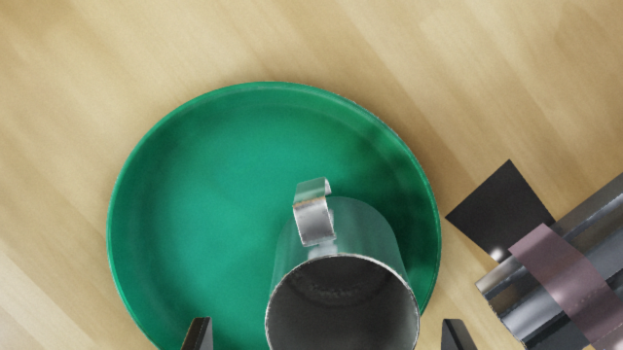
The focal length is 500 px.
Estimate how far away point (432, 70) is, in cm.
27.6
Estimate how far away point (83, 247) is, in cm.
30.3
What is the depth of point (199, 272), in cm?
30.2
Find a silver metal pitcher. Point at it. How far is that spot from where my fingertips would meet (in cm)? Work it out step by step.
Where the fingertips would meet: pixel (327, 322), depth ≈ 20.3 cm
Silver metal pitcher: pixel (318, 291), depth ≈ 30.1 cm
Forward = object depth - fingertip depth = 30.1 - 20.3 = 9.8 cm
Right of the fingertips ≈ -0.2 cm
Down from the fingertips ≈ 1.0 cm
Distance = √(forward² + right² + down²) = √(9.8² + (-0.2)² + 1.0²) = 9.9 cm
